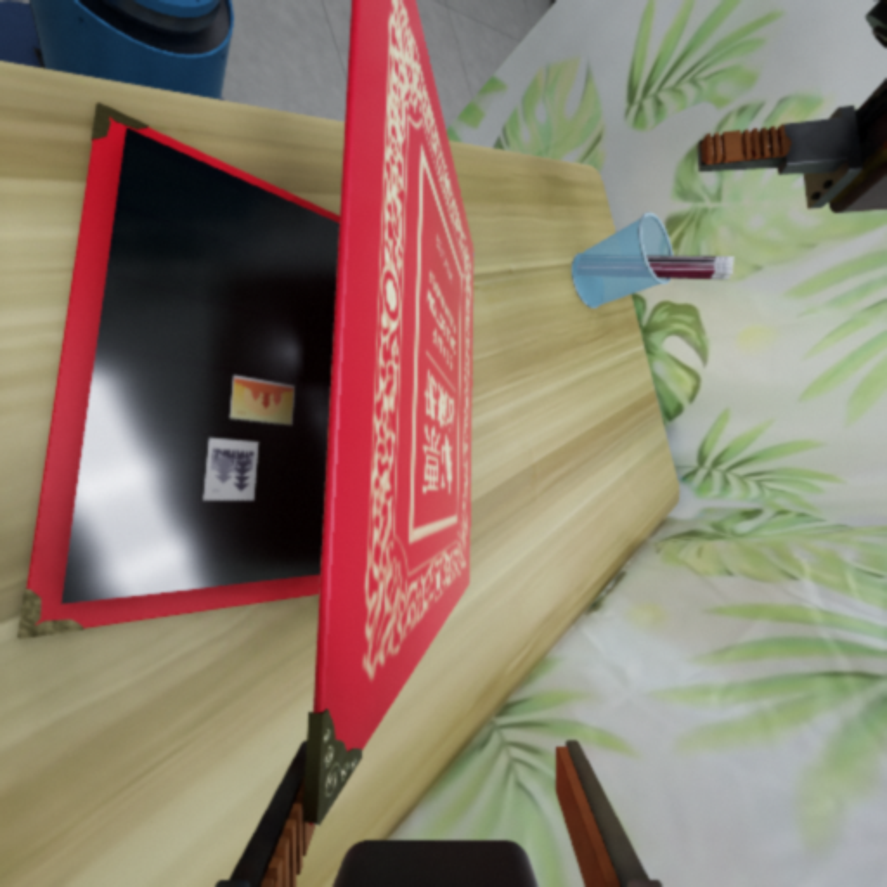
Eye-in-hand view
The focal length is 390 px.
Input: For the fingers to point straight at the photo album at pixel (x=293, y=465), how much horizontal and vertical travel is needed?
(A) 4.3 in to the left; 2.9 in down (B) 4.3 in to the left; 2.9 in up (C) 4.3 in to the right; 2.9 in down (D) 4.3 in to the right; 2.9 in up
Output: B
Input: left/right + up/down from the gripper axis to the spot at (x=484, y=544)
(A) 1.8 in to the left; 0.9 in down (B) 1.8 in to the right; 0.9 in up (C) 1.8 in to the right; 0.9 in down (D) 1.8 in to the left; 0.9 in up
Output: C
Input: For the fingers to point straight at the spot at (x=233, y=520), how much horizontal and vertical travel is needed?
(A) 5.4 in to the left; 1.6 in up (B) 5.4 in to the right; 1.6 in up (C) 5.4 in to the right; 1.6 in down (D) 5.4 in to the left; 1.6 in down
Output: A
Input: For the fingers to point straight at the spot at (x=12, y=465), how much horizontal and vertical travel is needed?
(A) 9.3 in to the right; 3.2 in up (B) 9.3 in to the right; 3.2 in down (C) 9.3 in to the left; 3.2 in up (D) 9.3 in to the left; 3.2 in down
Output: C
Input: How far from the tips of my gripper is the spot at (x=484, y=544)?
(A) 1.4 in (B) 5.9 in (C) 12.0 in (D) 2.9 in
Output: C
